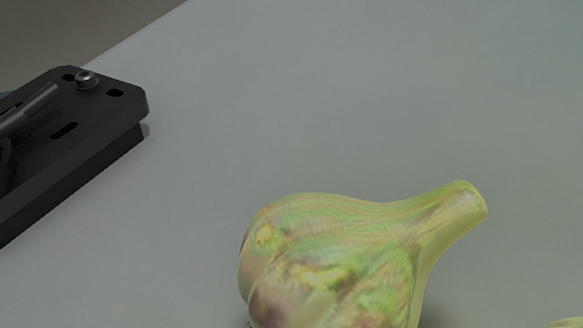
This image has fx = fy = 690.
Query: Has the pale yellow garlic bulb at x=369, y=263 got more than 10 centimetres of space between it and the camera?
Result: yes
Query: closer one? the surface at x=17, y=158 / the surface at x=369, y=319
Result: the surface at x=369, y=319
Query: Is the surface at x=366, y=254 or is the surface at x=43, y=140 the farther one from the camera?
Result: the surface at x=43, y=140
